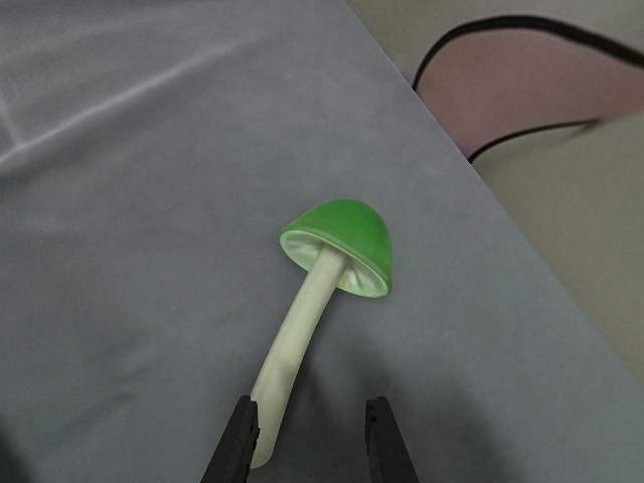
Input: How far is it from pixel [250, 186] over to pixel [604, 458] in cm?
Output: Somewhere around 33.9cm.
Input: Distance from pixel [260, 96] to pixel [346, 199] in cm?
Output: My estimate is 14.1cm.
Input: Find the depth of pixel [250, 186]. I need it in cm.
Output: I'd say 18.4cm.
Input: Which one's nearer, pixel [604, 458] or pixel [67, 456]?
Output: Pixel [67, 456] is closest.
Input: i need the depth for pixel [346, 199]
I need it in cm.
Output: Somewhere near 13.5cm.
